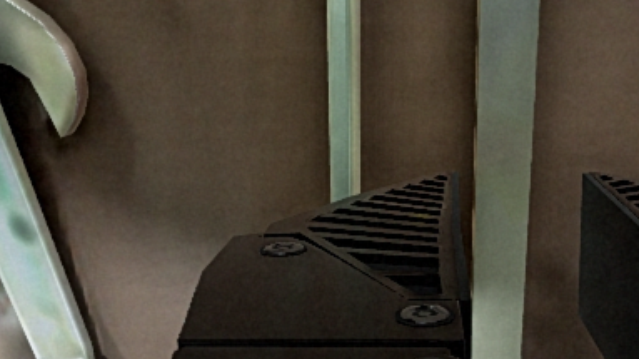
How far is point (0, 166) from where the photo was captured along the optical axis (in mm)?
159

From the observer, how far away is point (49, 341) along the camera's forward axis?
7.08 inches

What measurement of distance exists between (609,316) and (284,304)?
0.06 meters

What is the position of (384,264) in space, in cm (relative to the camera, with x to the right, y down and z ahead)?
(0.8, 1.0, 8.5)

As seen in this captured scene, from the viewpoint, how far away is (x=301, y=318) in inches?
2.65

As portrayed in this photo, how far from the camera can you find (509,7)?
0.440 ft

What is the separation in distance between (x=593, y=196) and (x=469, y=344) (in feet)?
0.20

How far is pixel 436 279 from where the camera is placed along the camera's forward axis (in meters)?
0.08

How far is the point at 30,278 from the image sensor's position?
17.2 centimetres

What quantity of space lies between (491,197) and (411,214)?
5.3 centimetres

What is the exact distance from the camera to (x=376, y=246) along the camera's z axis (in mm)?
91

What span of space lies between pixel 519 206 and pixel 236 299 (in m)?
0.09

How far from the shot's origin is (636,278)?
0.09 m

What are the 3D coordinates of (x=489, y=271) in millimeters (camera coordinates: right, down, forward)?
(38, 20, 158)

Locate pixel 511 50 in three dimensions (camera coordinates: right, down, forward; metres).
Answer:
(0.037, -0.025, 0.138)

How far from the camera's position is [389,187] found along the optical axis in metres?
0.12
